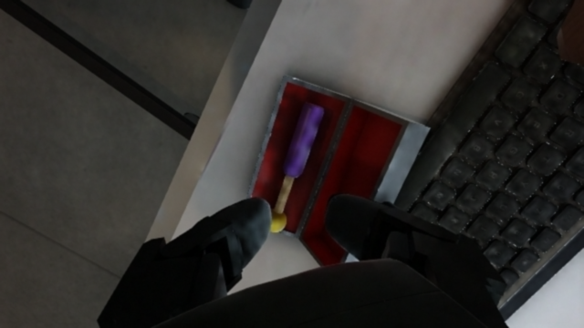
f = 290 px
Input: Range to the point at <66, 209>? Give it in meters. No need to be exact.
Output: In this image, the depth of the point at <66, 209> is roughly 1.12 meters.
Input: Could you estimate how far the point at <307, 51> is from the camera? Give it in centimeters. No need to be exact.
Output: The depth of the point at <307, 51> is 19 centimeters.
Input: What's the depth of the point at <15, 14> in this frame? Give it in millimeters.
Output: The point at <15, 14> lies at roughly 791 millimeters from the camera.
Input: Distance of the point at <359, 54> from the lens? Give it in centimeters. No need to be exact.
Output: From the lens, the point at <359, 54> is about 19 centimeters away.
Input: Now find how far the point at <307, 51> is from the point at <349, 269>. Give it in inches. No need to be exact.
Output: The direct distance between the point at <349, 269> and the point at <307, 51> works out to 6 inches.
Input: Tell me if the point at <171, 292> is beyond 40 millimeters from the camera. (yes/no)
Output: yes
